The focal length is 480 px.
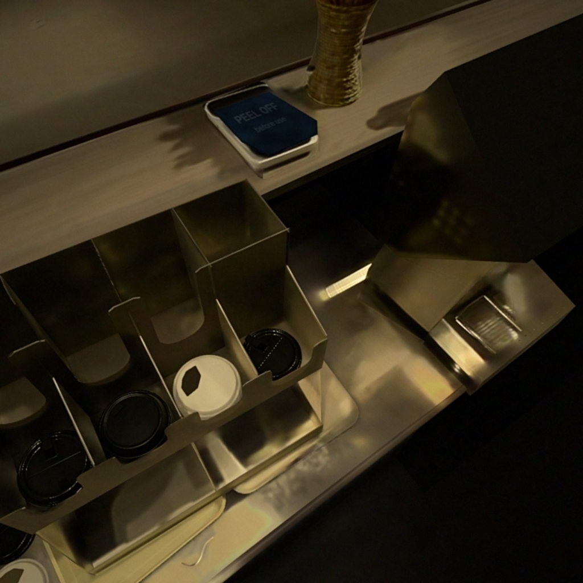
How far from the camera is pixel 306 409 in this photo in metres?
0.859

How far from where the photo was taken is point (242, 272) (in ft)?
1.947

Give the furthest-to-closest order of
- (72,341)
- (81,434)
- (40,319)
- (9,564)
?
(9,564), (72,341), (40,319), (81,434)

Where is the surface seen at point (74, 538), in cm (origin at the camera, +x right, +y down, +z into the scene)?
(-31.2, 35.7, 69.6)

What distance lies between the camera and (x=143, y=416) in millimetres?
603

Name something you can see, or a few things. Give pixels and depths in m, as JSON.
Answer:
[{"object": "blue cover", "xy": [254, 124], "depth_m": 0.815}, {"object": "white scale", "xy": [263, 168], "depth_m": 0.769}]

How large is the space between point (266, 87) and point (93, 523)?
2.610 feet

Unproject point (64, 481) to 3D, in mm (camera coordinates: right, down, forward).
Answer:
(-266, 223, 567)

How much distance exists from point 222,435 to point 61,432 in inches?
11.63

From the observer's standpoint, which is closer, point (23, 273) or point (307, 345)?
point (23, 273)

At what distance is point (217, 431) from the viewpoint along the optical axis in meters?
0.840

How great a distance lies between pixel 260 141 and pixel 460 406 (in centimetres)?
78.8

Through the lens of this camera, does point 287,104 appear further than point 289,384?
Yes

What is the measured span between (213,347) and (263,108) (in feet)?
1.421

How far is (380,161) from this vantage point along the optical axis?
127.8cm

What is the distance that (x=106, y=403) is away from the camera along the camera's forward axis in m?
0.641

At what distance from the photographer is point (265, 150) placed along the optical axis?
775mm

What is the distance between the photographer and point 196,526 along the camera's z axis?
75.8 centimetres
